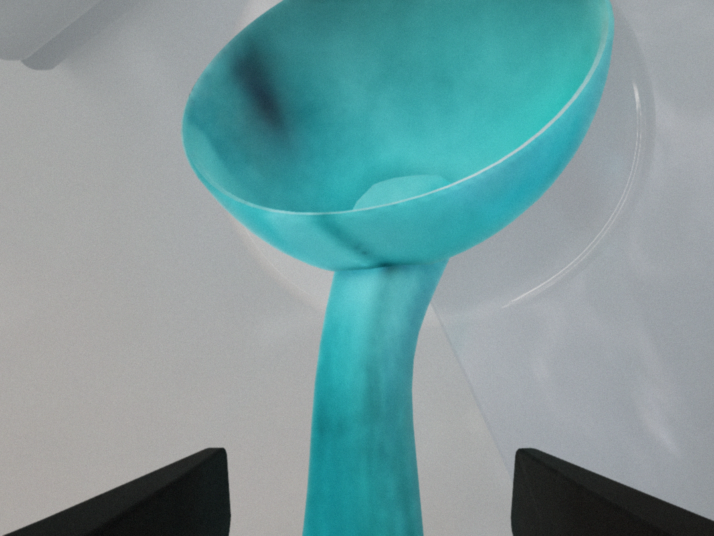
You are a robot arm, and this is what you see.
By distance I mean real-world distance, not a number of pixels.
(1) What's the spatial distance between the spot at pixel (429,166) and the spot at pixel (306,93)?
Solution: It's about 4.6 centimetres.
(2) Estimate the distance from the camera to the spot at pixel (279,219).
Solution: The spot at pixel (279,219) sits about 8.0 centimetres away.
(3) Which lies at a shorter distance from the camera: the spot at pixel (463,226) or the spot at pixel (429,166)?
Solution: Looks like the spot at pixel (463,226).
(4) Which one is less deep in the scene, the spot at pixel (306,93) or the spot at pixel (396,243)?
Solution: Should be the spot at pixel (396,243).
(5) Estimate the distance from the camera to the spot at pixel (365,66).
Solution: Approximately 14.6 centimetres.
